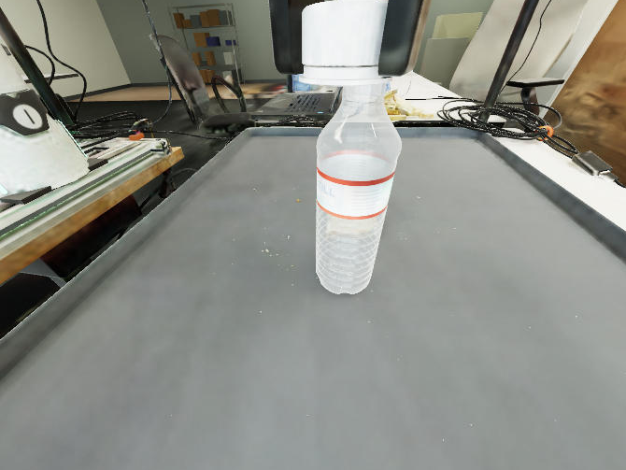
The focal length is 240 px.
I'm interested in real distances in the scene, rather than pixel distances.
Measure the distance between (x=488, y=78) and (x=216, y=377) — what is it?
197.4 cm

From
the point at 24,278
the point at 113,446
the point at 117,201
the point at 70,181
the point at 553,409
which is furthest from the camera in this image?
the point at 24,278

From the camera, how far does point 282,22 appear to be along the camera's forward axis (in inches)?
2.38

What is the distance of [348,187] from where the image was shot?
167 mm

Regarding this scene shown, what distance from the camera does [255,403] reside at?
0.575 ft

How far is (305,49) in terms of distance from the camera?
6.3 cm

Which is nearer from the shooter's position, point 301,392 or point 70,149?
point 301,392

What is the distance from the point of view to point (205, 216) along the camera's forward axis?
36.4cm

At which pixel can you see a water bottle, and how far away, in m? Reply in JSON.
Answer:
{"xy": [358, 172], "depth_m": 0.159}

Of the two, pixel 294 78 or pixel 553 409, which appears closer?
pixel 553 409

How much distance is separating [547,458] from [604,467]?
3.1 centimetres

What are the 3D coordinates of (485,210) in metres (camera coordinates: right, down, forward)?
(0.256, -0.038, 0.374)

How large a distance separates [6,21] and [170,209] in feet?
1.957

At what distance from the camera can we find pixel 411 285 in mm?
263

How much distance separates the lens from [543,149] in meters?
0.569

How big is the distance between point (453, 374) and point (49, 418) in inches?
12.16

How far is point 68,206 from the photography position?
0.405 meters

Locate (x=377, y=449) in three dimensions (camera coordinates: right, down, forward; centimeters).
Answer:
(4.1, 14.0, 15.8)
